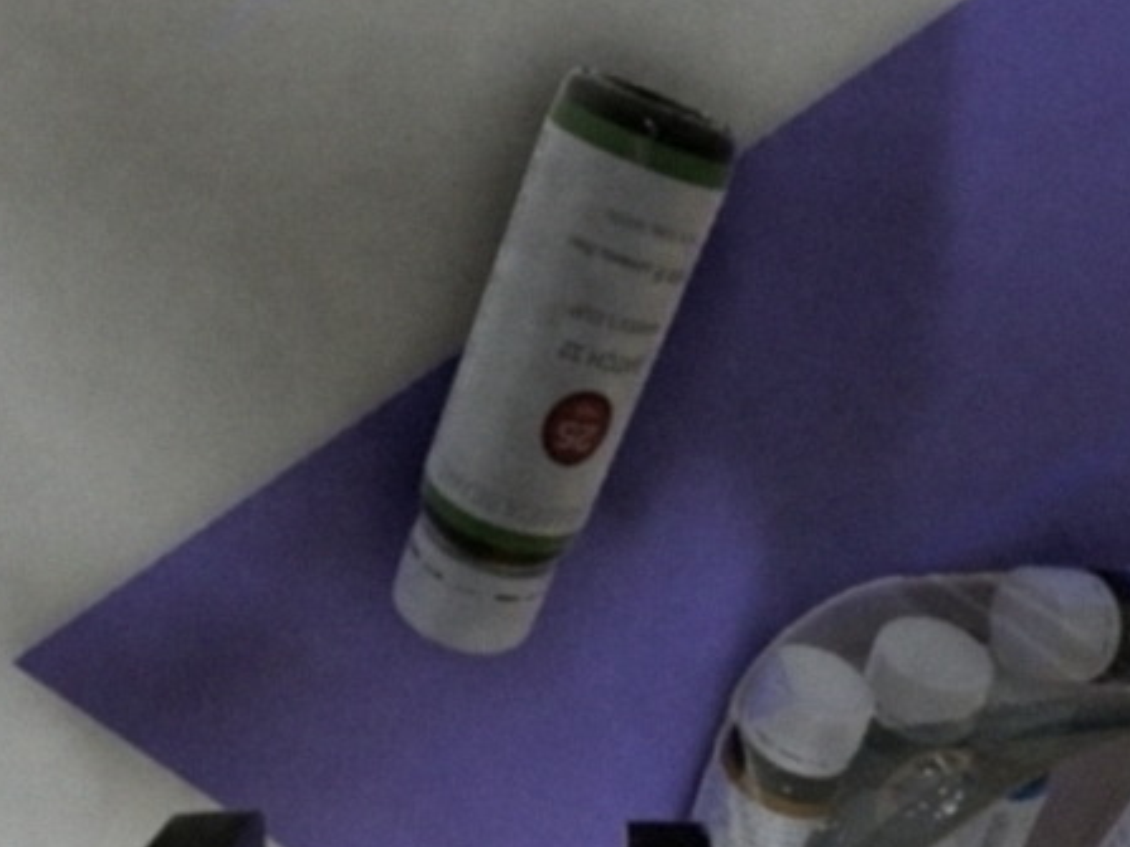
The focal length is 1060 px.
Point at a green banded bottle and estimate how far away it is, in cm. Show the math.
Pixel: (559, 337)
Endpoints: (440, 644), (659, 96)
Apparent size = √((659 − 440)² + (644 − 96)²) = 590 px
Physical size ≈ 7.9 cm
Depth = focal length × physical size ÷ apparent size = 1060 × 7.9 ÷ 590 = 14.2 cm
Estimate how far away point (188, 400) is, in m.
0.145
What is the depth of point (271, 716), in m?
0.175
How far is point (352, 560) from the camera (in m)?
0.164
